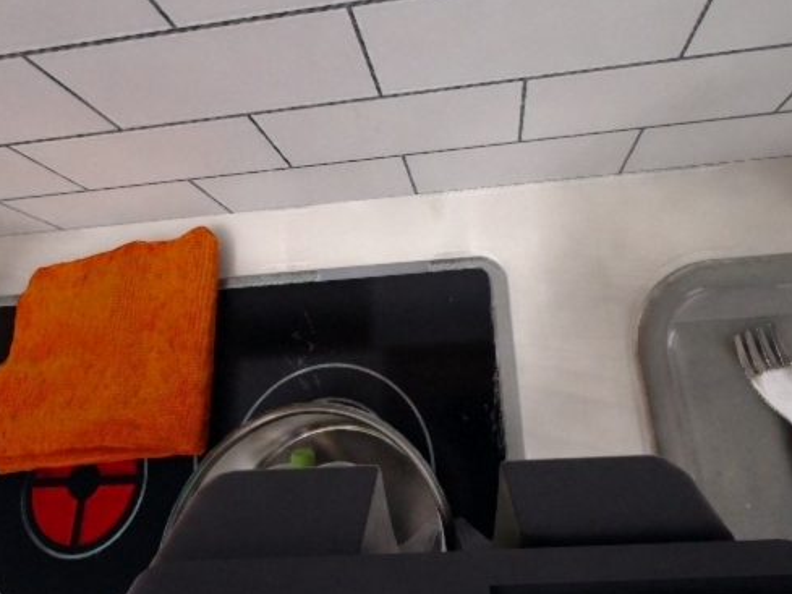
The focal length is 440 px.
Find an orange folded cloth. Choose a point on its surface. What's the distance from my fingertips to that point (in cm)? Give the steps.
Where the fingertips would meet: pixel (446, 529), depth: about 14.5 cm
Orange folded cloth: pixel (135, 321), depth: about 21.0 cm
Ahead = object depth - fingertip depth = 21.0 - 14.5 = 6.5 cm
Right of the fingertips: about -14.6 cm
Down from the fingertips: about -6.2 cm
Distance = sqrt(ahead^2 + right^2 + down^2) = sqrt(6.5^2 + (-14.6)^2 + (-6.2)^2) = 17.1 cm
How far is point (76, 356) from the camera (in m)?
0.207
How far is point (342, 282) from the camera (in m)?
0.210
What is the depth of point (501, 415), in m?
0.184
